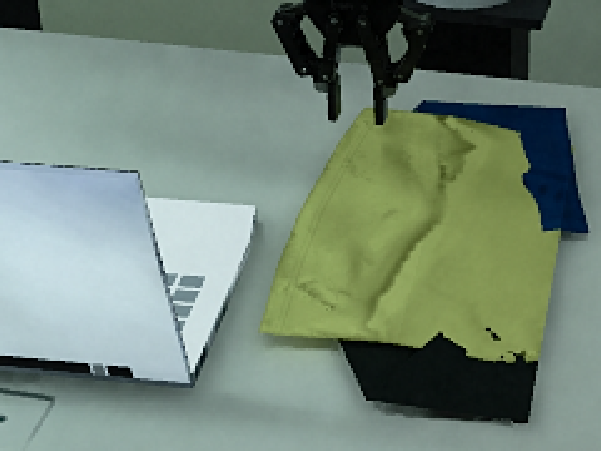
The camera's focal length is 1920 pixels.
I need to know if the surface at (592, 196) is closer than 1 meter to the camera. no
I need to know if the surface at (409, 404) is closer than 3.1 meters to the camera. yes
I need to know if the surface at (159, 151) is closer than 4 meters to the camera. yes
